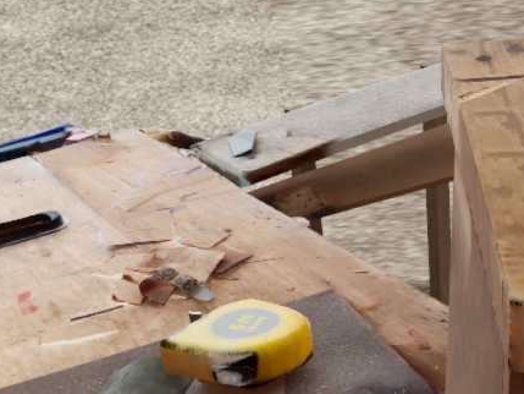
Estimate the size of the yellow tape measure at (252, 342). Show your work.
Actual size ≈ 9.8 cm
Edges: (162, 364), (309, 329)
Size in pixels = √((309 − 162)² + (364 − 329)²) = 151 px
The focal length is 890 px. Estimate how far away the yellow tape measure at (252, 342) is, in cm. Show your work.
Depth = focal length × actual size / size in pixels = 890 × 9.8 / 151 = 57.8 cm
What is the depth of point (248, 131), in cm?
155.7
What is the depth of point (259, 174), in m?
1.420
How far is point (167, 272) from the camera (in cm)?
74.6
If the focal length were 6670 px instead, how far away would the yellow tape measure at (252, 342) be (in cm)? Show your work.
Depth = focal length × actual size / size in pixels = 6670 × 9.8 / 151 = 432.9 cm
